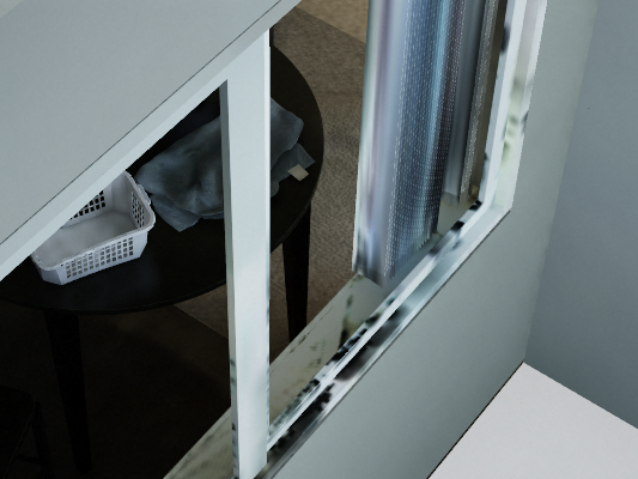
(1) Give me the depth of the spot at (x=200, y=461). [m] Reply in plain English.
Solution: In this image, the depth of the spot at (x=200, y=461) is roughly 3.19 m.
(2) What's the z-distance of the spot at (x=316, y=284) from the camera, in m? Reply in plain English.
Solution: From the lens, the spot at (x=316, y=284) is about 4.61 m away.
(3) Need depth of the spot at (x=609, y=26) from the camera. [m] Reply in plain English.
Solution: Seen from the camera, the spot at (x=609, y=26) lies at a depth of 3.48 m.
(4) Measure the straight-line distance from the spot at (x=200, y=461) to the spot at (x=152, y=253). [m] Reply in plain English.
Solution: A straight line from the spot at (x=200, y=461) to the spot at (x=152, y=253) would be 0.67 m long.
